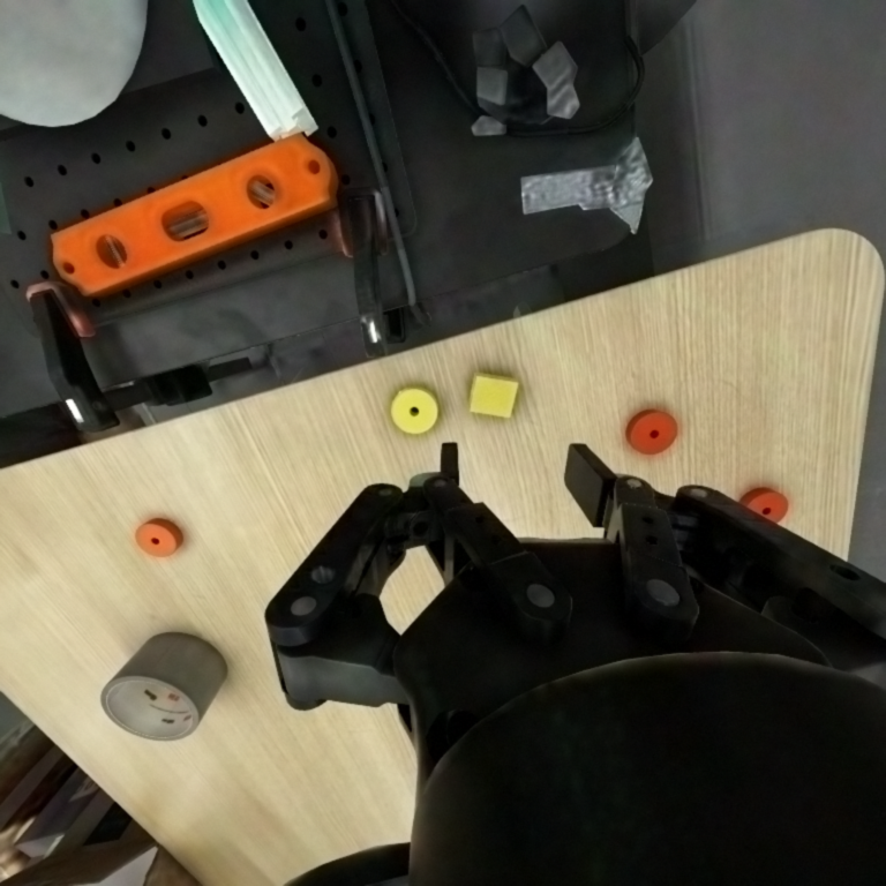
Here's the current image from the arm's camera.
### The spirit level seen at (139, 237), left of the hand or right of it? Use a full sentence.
In this image, the spirit level seen at (139, 237) sits on the gripper's left.

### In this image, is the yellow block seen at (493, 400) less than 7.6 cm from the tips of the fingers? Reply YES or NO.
NO

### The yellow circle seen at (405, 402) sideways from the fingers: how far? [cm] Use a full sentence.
Compared with the fingertips, the yellow circle seen at (405, 402) sits off to the side by 6.1 cm to the left.

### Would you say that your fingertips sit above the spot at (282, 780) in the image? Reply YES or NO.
YES.

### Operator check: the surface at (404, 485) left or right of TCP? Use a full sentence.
With respect to the fingers, the surface at (404, 485) is located on the left.

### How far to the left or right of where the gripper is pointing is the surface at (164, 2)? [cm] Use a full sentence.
With respect to the gripper tips, the lateral displacement of the surface at (164, 2) is 17.5 cm to the left.

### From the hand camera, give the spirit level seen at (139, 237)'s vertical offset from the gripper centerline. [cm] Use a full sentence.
The vertical component of the spirit level seen at (139, 237)'s offset from the gripper axis, in the wrist image, is 10.7 cm up.

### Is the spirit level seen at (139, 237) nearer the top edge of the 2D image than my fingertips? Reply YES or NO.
YES.

